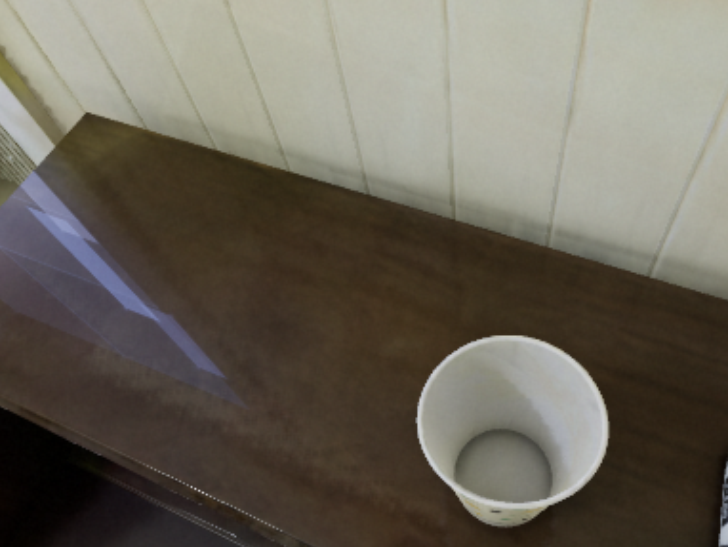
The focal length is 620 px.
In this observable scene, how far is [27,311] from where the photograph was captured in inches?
20.15

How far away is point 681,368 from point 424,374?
17.3cm

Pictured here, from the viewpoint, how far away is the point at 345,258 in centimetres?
49.3

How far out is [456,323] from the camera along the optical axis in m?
0.45

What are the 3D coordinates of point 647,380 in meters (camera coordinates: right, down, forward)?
(0.189, 0.071, 0.399)

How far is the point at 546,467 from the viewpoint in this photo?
371 mm

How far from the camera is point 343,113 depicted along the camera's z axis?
19.69 inches

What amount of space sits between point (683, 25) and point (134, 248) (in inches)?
16.65

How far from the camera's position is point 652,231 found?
0.44m

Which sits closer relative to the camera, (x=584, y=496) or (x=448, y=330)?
(x=584, y=496)

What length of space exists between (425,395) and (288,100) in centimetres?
30.7

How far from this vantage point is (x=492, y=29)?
0.38 meters

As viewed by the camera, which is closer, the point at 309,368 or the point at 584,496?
the point at 584,496

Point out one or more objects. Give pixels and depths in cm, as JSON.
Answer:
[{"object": "white patterned paper cup", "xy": [515, 425], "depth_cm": 38.2}]

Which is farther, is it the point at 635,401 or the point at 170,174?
the point at 170,174

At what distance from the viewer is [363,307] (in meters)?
0.47

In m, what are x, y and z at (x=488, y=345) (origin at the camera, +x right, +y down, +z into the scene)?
(0.064, 0.038, 0.314)

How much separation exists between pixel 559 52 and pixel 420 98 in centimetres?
11.0
